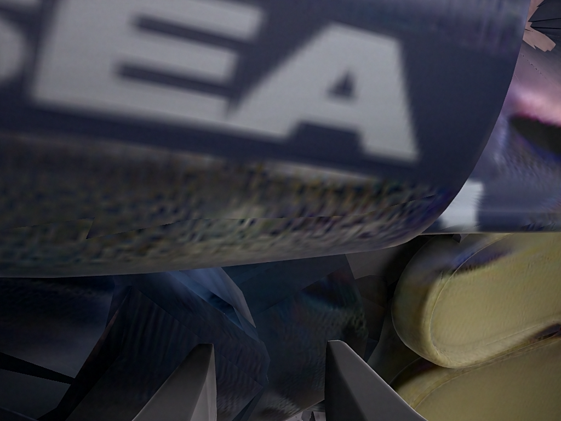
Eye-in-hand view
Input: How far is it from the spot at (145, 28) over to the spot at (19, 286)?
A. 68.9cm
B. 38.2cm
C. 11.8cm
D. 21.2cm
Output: C
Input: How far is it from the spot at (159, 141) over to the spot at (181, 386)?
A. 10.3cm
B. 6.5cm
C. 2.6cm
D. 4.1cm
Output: D
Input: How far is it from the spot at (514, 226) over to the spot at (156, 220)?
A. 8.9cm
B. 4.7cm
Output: A
